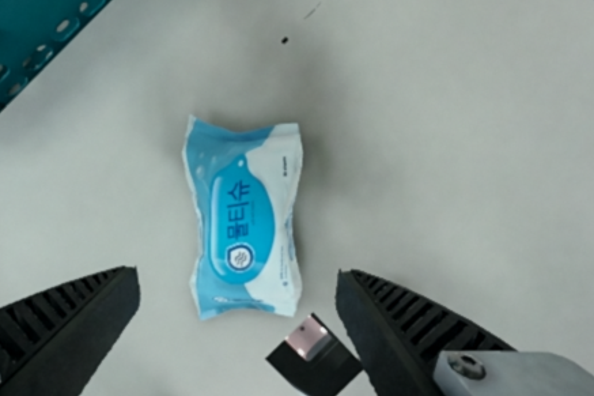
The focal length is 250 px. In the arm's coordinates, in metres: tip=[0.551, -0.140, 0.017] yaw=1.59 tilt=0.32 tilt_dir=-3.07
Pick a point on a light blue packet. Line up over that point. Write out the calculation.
Light blue packet: pixel (248, 266)
Spot straight below the gripper: (244, 270)
Gap right in the image ~ 0.002 m
Gap up in the image ~ 0.004 m
Image right, in the arm's axes = (cos(yaw), sin(yaw)) = (cos(1.59), sin(1.59)) = (-0.019, 1.000)
Image up, in the arm's axes = (-sin(yaw), cos(yaw)) = (-1.000, -0.019)
Move = gap right * image right + gap up * image up = 0.002 * (-0.019, 1.000) + 0.004 * (-1.000, -0.019) = (-0.004, 0.002) m
New position = tip + move = (0.551, -0.140) + (-0.004, 0.002) = (0.547, -0.138) m
Length of the move = sqrt((-0.004)**2 + 0.002**2) = 0.004 m
Lined up before the move (within 0.02 m)? 0.004 < 0.02, so yes
